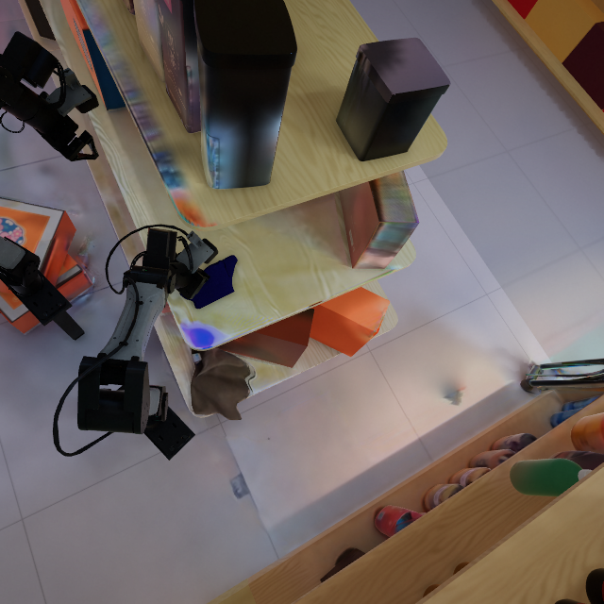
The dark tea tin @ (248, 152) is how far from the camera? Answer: Approximately 67.2 cm
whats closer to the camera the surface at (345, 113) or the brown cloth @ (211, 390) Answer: The surface at (345, 113)
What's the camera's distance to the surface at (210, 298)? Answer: Approximately 104.5 cm
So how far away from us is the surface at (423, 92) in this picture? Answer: Approximately 69.8 cm
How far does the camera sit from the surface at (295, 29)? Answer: Approximately 93.9 cm
